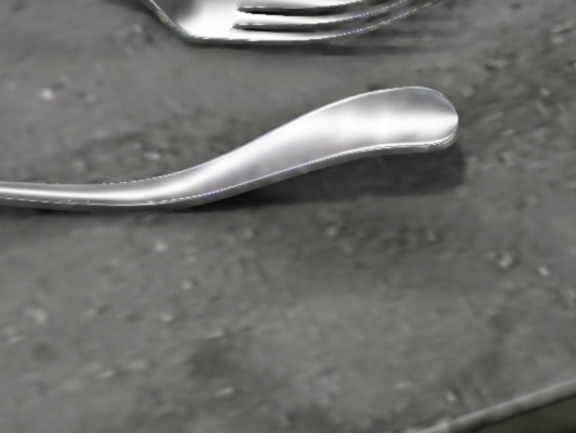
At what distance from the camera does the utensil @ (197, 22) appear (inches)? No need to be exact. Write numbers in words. nineteen inches
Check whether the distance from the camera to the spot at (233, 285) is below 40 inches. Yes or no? yes
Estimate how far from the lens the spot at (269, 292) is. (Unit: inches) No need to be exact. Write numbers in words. seventeen inches
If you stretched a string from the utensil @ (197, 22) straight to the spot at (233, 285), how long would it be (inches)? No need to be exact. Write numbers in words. three inches
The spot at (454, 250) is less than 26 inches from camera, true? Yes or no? yes
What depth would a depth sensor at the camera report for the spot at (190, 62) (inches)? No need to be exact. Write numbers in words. nineteen inches
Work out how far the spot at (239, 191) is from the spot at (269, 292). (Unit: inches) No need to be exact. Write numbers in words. one inch
